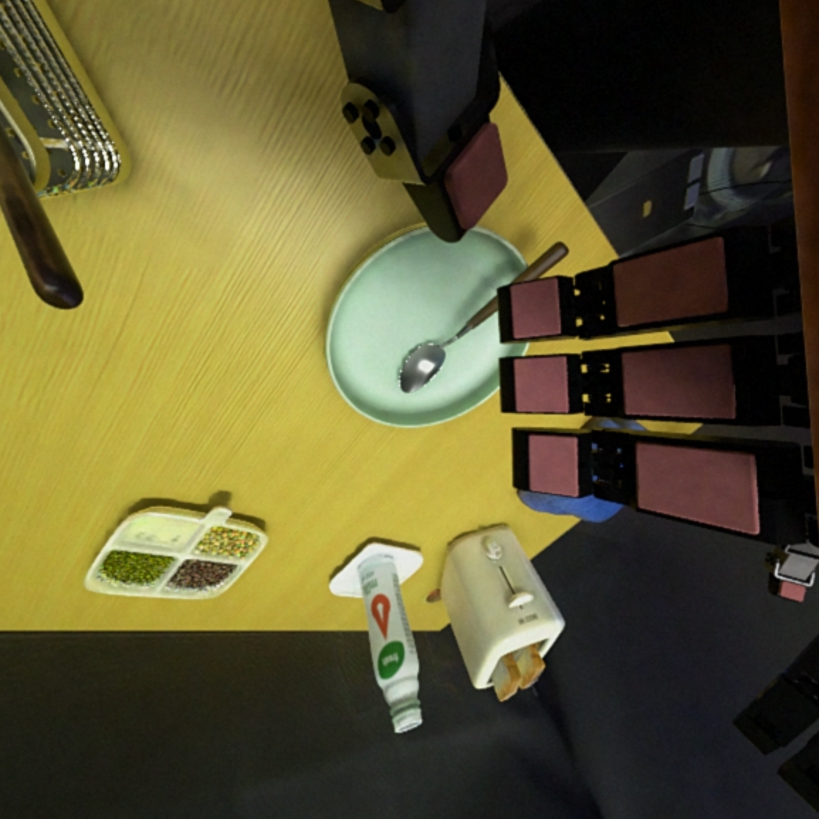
Exceeds 30 mm in width: the white drink bottle? Yes.
Give me the range from the camera to the white square coaster. Reply in plain English. I'd say 542 mm.
what depth is the white divided tray at
Reply in plain English. Depth: 375 mm.
